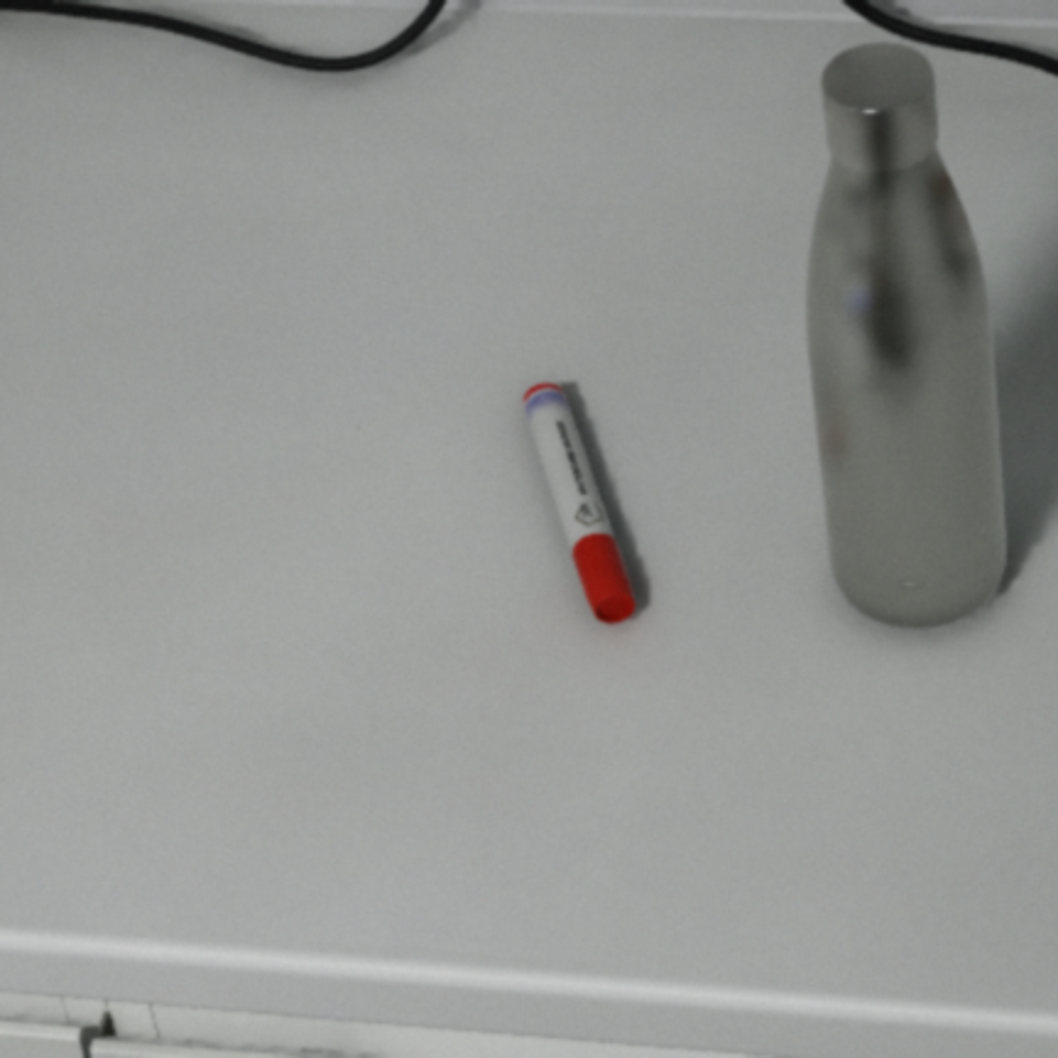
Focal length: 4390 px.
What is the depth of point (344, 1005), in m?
1.638
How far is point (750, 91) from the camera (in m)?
1.973
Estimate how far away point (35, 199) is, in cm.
197.8
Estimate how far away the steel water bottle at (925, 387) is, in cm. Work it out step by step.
True span ≈ 6.9 cm
Edge pixels: (813, 396), (996, 383)
Apparent span = √((996 − 813)² + (396 − 383)²) = 183 px
Depth = focal length × true span / apparent span = 4390 × 6.9 / 183 = 165.5 cm
